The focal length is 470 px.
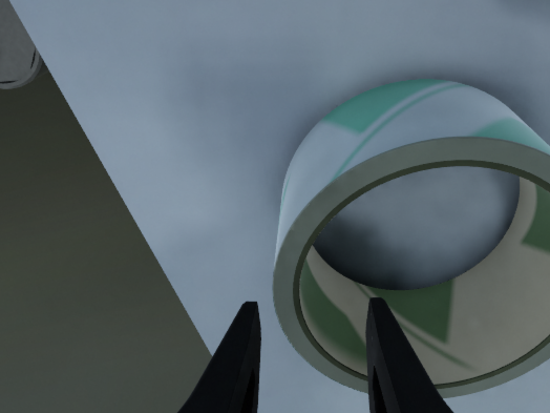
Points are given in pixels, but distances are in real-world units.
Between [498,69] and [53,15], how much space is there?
13.1 centimetres

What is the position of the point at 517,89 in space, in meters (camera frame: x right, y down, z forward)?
(0.076, -0.036, 0.142)

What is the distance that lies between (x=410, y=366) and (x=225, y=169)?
0.324 feet

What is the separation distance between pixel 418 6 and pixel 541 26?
3.7cm

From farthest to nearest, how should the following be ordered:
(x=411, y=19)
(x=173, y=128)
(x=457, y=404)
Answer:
(x=457, y=404)
(x=173, y=128)
(x=411, y=19)

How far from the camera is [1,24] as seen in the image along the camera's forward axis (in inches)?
18.58

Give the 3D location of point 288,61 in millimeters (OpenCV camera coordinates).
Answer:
(4, -43, 143)

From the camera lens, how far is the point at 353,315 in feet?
0.541

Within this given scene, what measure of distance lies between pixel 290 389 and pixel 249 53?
15.2 cm

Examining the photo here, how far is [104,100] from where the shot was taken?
0.154 m

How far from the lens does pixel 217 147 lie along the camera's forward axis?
0.160 meters

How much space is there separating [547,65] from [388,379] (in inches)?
4.35

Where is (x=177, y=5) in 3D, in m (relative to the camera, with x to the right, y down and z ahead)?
(-0.027, -0.057, 0.138)

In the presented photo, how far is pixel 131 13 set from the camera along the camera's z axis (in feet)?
0.460

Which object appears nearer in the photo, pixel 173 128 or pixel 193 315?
pixel 173 128

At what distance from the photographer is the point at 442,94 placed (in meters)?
0.129

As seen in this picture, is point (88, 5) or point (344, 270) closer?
point (88, 5)

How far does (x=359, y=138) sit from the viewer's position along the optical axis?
0.119 m

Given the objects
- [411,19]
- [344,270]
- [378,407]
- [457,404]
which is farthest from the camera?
[457,404]

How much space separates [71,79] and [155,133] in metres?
0.029

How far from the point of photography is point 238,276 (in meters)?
0.187

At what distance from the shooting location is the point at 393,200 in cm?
16.5

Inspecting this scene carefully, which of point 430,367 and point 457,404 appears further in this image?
point 457,404
